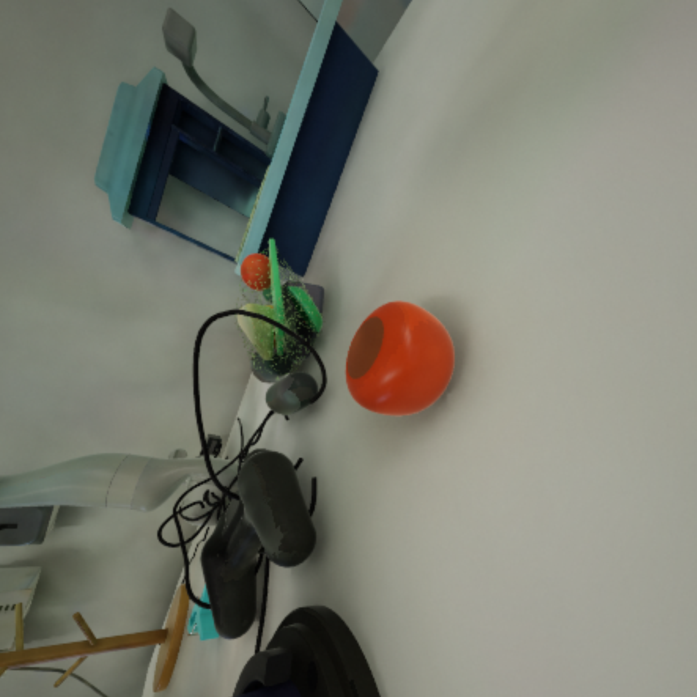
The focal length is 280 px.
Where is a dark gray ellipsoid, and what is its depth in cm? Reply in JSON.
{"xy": [293, 401], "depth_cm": 26.2}
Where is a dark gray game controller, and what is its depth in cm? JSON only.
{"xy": [249, 526], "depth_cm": 22.2}
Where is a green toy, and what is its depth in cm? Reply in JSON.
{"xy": [302, 295], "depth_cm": 27.7}
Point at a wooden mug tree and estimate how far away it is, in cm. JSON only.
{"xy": [5, 661], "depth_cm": 43.4}
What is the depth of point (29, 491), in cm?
33.0
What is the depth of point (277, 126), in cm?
54.3
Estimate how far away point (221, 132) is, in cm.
52.8
